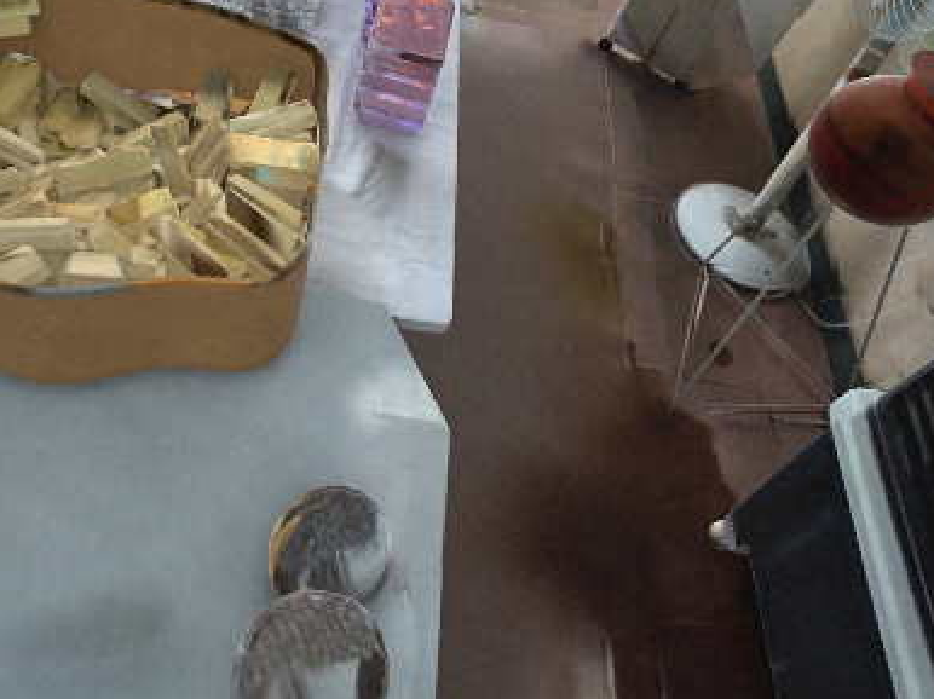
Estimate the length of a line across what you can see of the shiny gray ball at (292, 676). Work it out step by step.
Real size: about 14.6 cm
Endpoints: (229, 676), (388, 676)
Size in pixels = 388 - 229 = 159 px
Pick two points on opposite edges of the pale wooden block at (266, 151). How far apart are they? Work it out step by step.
Real size: about 10.7 cm
Endpoints: (227, 146), (316, 159)
Size in pixels = sqrt((316 - 227)^2 + (159 - 146)^2) = 90 px
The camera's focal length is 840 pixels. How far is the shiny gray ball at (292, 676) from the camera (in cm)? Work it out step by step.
Depth = focal length * real size / size in pixels = 840 * 14.6 / 159 = 77.1 cm
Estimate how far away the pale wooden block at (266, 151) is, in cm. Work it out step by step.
Depth = focal length * real size / size in pixels = 840 * 10.7 / 90 = 99.9 cm
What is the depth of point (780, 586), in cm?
164.1
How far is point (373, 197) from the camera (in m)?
1.277
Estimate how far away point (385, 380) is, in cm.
109.4
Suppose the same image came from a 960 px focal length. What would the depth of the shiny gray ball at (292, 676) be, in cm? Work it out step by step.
Depth = focal length * real size / size in pixels = 960 * 14.6 / 159 = 88.2 cm
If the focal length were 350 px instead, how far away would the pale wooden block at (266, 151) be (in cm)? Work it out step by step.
Depth = focal length * real size / size in pixels = 350 * 10.7 / 90 = 41.6 cm
